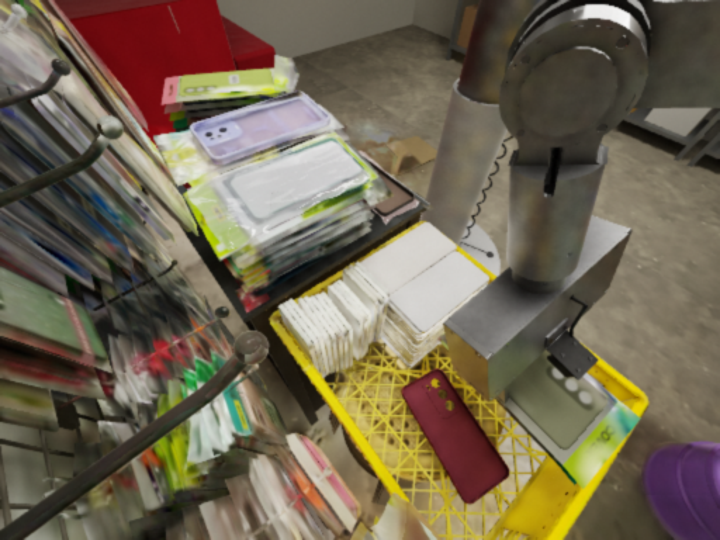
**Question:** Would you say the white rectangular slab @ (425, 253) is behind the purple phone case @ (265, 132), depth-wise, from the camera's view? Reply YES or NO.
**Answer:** YES.

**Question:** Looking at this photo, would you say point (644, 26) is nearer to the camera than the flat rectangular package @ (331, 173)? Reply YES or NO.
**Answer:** YES.

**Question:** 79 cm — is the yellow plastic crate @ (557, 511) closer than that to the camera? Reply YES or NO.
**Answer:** YES.

